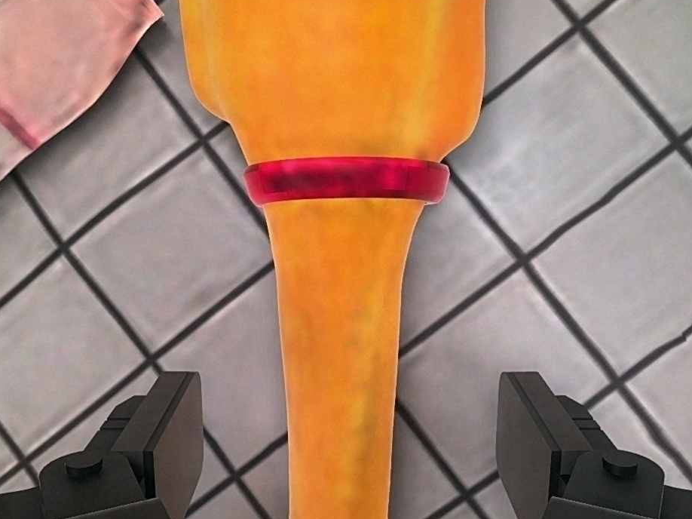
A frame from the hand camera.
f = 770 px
Depth check: is the spot at (90,478) in front of the spot at (4,133) from the camera's point of view? Yes or no? Answer: Yes.
How far back from the lens is the spot at (380,500)? Answer in a sentence. Answer: It's about 167 mm away.
The spot at (311,479) is how far from the camera? Tell me briefly. Answer: Approximately 165 mm.
I'd like the distance from the camera to the spot at (429,62). Tell me briefly. Answer: 157 mm or so.
The spot at (275,231) is how far from the camera? Answer in a sentence. Answer: It's 165 mm away.
i need the depth for the spot at (366,204)
Answer in a sentence. Answer: I'd estimate 156 mm.
